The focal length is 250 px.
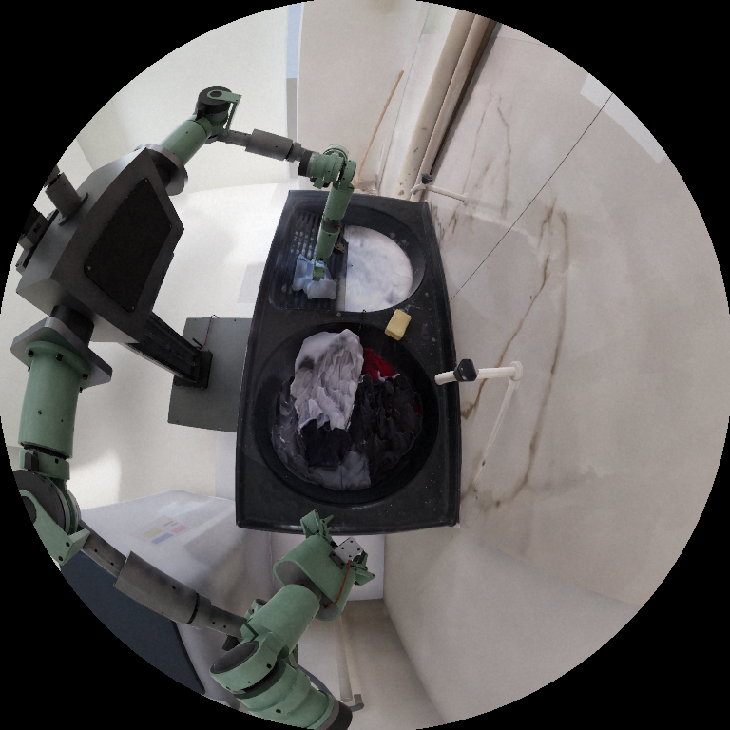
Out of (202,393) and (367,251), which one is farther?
(202,393)

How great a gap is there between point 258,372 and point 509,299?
1.918 feet

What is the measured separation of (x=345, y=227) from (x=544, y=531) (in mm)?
1055

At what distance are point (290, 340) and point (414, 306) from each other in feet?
1.18

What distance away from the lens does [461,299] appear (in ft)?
2.01

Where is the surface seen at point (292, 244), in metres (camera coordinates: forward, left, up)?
(0.753, 0.241, 0.398)

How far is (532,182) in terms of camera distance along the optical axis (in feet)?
0.99

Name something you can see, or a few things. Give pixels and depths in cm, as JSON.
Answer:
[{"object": "white tap", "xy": [518, 370], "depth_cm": 38.3}, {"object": "drain pipe", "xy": [339, 635], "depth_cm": 66.1}, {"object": "crumpled pale grey garment", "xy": [316, 369], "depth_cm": 64.2}]

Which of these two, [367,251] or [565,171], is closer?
[565,171]

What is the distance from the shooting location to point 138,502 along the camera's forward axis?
2.204ft

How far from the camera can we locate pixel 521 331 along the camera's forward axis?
0.39m

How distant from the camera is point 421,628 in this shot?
0.55 meters

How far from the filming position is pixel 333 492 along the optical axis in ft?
1.91

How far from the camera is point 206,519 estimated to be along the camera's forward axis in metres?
0.76

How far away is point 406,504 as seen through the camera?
54.9 centimetres

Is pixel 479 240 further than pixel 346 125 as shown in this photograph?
No

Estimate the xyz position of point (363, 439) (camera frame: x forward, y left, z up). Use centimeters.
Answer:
(63.2, 0.4, -19.1)

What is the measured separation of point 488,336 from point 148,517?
1.25 metres
